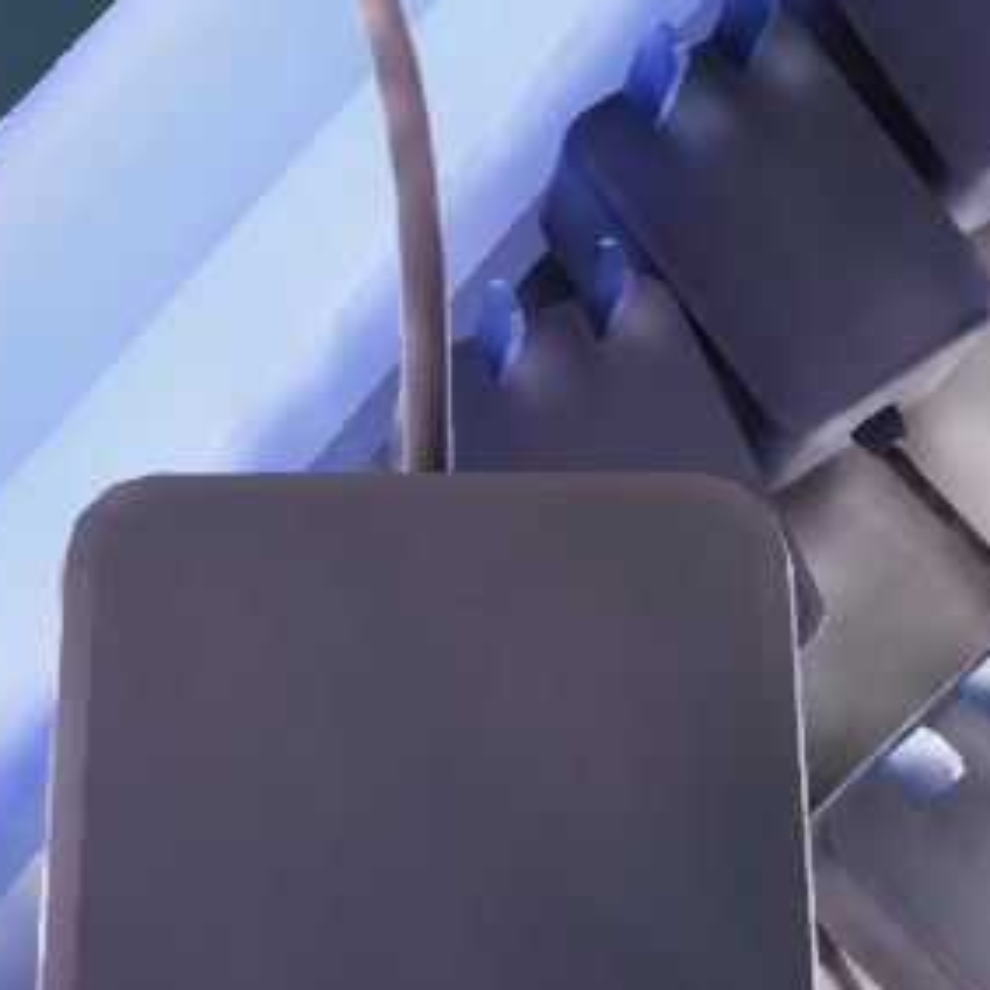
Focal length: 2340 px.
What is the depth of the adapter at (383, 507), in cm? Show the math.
Real size ≈ 3.1 cm
Edge pixels: (87, 503), (773, 513)
Apparent size = √((773 - 87)² + (513 - 503)²) = 686 px
Depth = focal length × real size / apparent size = 2340 × 3.1 / 686 = 10.6 cm
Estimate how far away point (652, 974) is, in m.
0.099
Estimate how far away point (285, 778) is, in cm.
10.2
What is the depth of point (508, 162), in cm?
29.3
